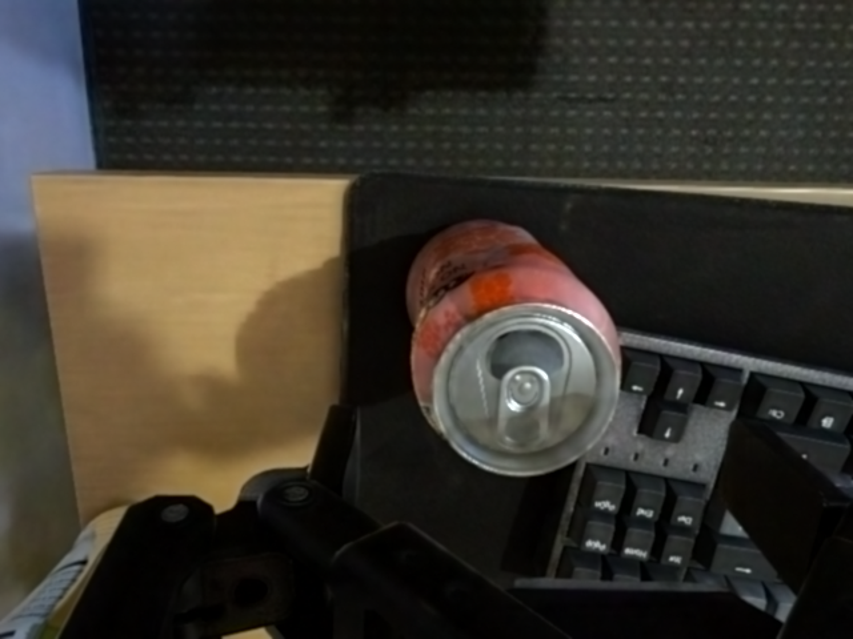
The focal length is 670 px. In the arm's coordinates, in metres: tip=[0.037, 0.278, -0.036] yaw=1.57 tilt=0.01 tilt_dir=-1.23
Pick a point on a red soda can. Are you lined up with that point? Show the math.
Red soda can: at (557, 398)
Going straight down, the gripper lands at: (520, 388)
Offset right in the picture ≈ 0.011 m
Offset up in the picture ≈ -0.004 m
Picture right, in the arm's axes = (cos(yaw), sin(yaw)) = (cos(1.57), sin(1.57)) = (0.001, 1.000)
Picture up, in the arm's axes = (-sin(yaw), cos(yaw)) = (-1.000, 0.001)
Move = offset right × picture right + offset up × picture up = 0.011 × (0.001, 1.000) + (-0.004) × (-1.000, 0.001) = (0.004, 0.011) m
Goal = tip + move = (0.037, 0.278) + (0.004, 0.011) = (0.041, 0.289) m
Distance to move = √(0.004² + 0.011²) = 0.012 m
Lined up (within 0.02 m)? 0.012 < 0.02, so yes
